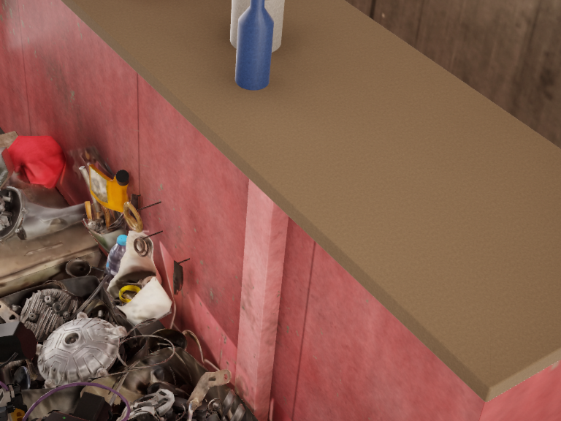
**Question:** How far is the orange container at (104,195) from me, looking through this camera?
**Answer:** 7.7 feet.

**Question:** Determine the distance from point (516,148) to the red cloth at (32,150).
**Answer:** 4.3 feet.

**Question:** Measure point (253,87) to the orange container at (104,195), straight line.
**Answer:** 2.0 feet.

**Question:** How far does point (426,42) lie from the point of view of this shot?
**Answer:** 9.1 feet.

**Question:** How far is the red cloth at (32,150) from me, looking through this camera?
**Answer:** 8.5 feet.

**Question:** State how much farther from the camera point (459,39) is than point (173,342).
**Answer:** 1.2 feet.

**Question:** How far does point (82,331) lie from the point of view of this shot?
**Answer:** 7.1 feet.

